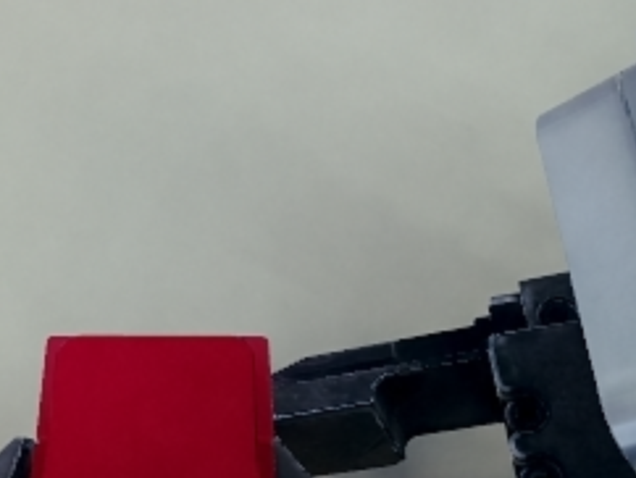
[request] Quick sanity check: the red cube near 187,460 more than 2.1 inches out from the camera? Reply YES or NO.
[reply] YES
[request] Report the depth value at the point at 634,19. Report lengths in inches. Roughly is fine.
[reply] 12
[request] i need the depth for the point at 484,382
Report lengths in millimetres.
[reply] 159
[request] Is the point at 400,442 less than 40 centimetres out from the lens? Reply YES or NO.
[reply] YES
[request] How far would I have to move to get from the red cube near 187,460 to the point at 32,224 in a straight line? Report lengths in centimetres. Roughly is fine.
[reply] 13
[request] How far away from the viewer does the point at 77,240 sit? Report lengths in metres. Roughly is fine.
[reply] 0.22
